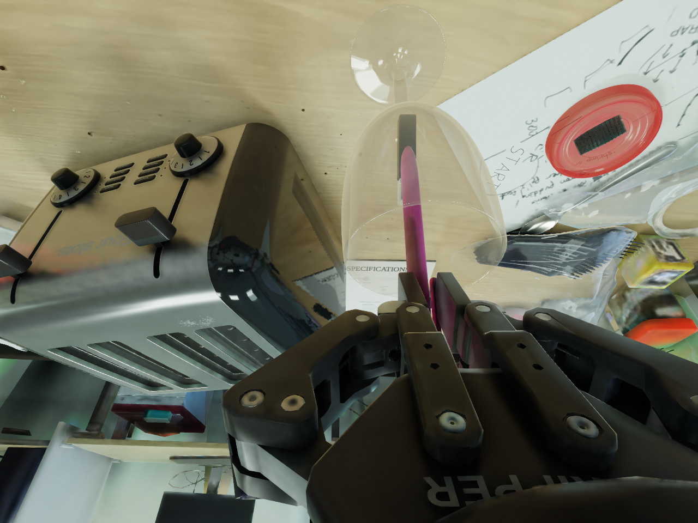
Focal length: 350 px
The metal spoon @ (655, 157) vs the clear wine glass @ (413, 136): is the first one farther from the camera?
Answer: Yep
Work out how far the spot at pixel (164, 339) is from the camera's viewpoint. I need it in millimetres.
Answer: 326 mm
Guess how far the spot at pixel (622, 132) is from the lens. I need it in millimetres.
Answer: 330 mm
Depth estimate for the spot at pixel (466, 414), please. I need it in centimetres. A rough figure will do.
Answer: 7 cm
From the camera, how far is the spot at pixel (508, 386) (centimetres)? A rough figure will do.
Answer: 9 cm
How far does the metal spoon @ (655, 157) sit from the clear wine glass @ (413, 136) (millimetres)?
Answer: 348 mm
